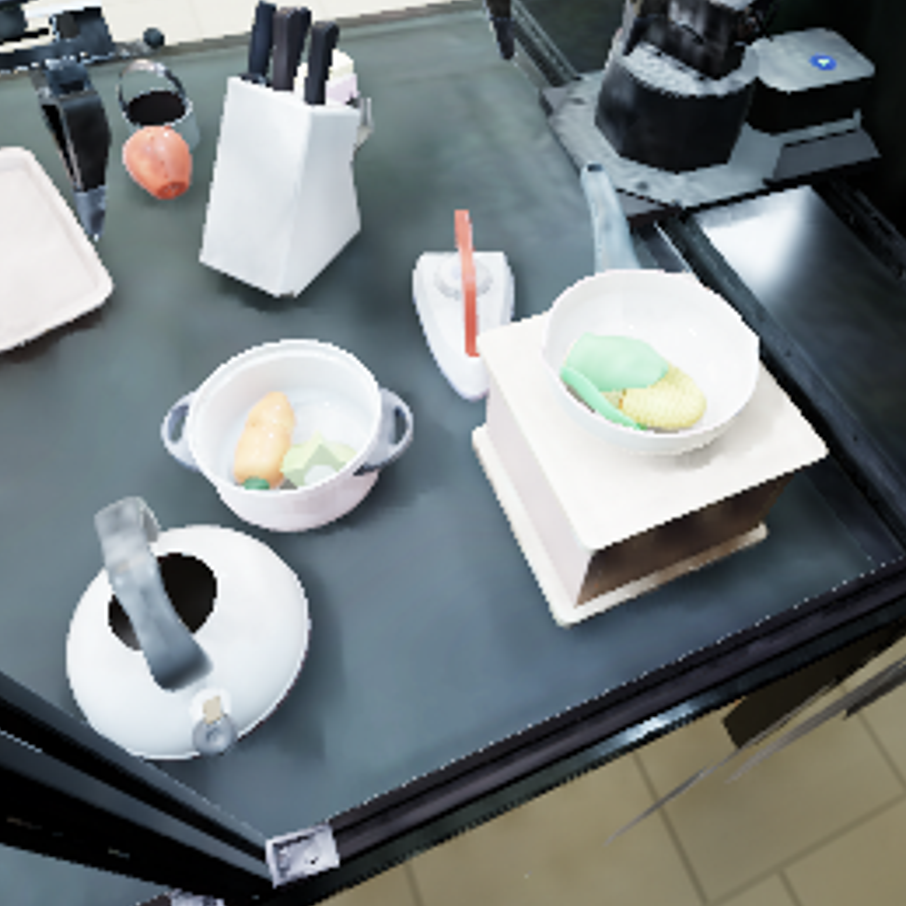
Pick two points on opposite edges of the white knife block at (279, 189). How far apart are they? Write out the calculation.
Physical size ~ 10.5 cm
Edges: (214, 179), (356, 202)
Size in pixels = sqrt((356 - 214)**2 + (202 - 179)**2) = 144 px
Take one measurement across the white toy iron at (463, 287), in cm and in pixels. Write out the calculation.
Physical size ~ 13.3 cm
Edges: (463, 210), (463, 394)
Size in pixels = 394 - 210 = 184 px
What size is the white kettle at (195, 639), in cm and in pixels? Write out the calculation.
Physical size ~ 11.9 cm
Edges: (73, 612), (303, 664)
Size in pixels = sqrt((303 - 73)**2 + (664 - 612)**2) = 236 px
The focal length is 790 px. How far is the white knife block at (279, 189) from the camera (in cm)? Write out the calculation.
Distance = focal length * physical size / size in pixels = 790 * 10.5 / 144 = 57.6 cm
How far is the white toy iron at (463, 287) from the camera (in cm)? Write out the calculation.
Distance = focal length * physical size / size in pixels = 790 * 13.3 / 184 = 57.1 cm
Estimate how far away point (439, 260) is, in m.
0.604
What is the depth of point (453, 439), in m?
0.544
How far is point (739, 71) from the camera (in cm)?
64.4
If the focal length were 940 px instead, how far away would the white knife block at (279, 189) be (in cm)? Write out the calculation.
Distance = focal length * physical size / size in pixels = 940 * 10.5 / 144 = 68.5 cm
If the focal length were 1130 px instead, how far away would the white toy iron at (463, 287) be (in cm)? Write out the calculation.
Distance = focal length * physical size / size in pixels = 1130 * 13.3 / 184 = 81.7 cm
